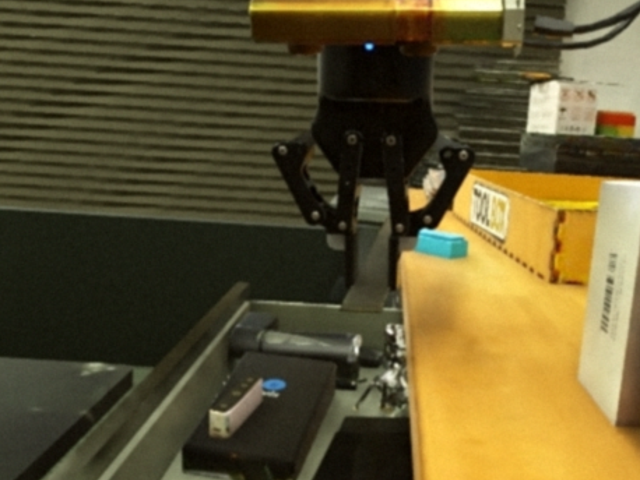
What's the length of the vector from the point at (x=621, y=130) to the point at (x=549, y=106) in metres? Format: JSON

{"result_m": 0.172}

What's the length of the vector from the point at (x=87, y=470) to the point at (x=471, y=154) in metres? Format: JSON

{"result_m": 0.319}

What's the length of the vector from the point at (x=336, y=6) to the point at (x=393, y=152) in metres? Format: JSON

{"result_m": 0.114}

Estimate the distance between the camera and the point at (x=336, y=6). (Unit: metres) Format: JSON

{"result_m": 0.366}

depth of the point at (x=87, y=470)
(Unit: metres) Format: JSON

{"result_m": 0.465}

Guess how far the point at (x=428, y=253) is from the lens. (Unit: metres) Format: JSON

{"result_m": 0.800}

